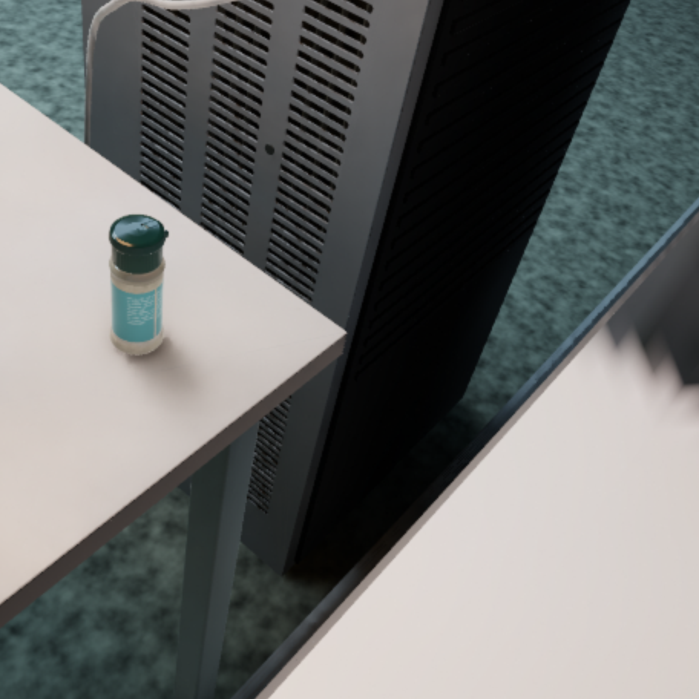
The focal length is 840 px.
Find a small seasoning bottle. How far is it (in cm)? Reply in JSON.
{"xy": [140, 321], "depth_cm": 58.3}
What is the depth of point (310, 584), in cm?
131.4
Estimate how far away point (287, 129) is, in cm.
85.4
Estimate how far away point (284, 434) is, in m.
1.111
